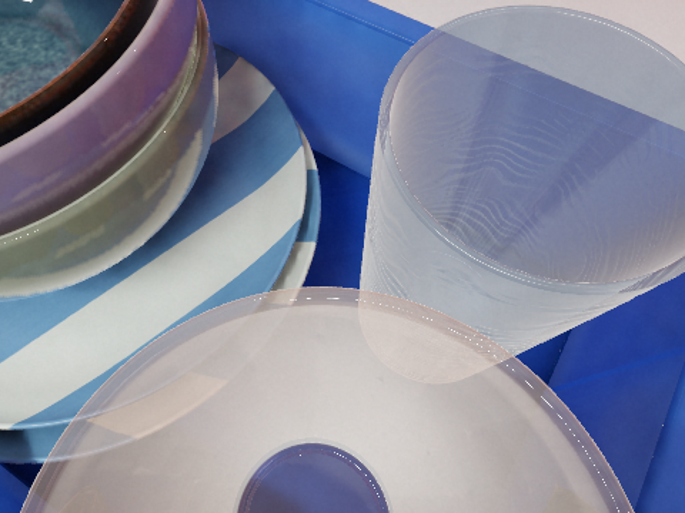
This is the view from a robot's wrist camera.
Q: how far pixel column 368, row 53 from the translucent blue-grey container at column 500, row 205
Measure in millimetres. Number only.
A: 81
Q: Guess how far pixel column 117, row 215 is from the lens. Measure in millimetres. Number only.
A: 145
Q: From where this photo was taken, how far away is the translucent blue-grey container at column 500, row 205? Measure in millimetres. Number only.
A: 215
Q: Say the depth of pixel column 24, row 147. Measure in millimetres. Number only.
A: 113
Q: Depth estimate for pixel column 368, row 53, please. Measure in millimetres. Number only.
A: 211
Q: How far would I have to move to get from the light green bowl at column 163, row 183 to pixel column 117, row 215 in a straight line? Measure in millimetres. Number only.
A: 17
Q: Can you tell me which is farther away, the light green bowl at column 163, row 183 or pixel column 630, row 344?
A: pixel column 630, row 344
